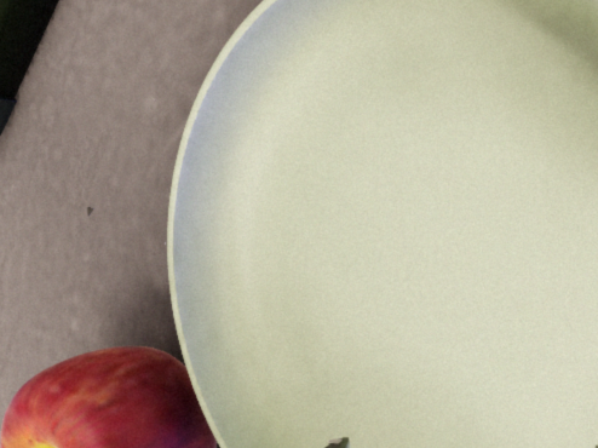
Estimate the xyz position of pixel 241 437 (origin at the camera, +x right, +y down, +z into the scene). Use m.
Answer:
(-0.019, 0.074, 0.282)

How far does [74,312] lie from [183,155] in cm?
13.6

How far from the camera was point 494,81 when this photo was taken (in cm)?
22.3

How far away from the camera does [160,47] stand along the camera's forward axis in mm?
321

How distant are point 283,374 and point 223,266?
0.144 feet

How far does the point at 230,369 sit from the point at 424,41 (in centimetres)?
13.4

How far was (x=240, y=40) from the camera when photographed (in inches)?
10.02

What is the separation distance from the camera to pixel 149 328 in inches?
13.58

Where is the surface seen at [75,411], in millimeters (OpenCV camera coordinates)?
(-73, 62, 278)

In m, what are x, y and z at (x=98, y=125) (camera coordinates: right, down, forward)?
(-0.083, -0.041, 0.352)

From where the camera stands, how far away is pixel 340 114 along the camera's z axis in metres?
0.26

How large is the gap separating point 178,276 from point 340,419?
0.245 ft

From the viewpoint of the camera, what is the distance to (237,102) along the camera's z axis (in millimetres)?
273

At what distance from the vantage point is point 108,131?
1.143 ft

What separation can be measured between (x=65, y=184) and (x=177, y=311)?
0.12m

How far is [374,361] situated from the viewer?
262 mm

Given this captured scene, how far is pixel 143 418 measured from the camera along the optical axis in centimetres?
28.5
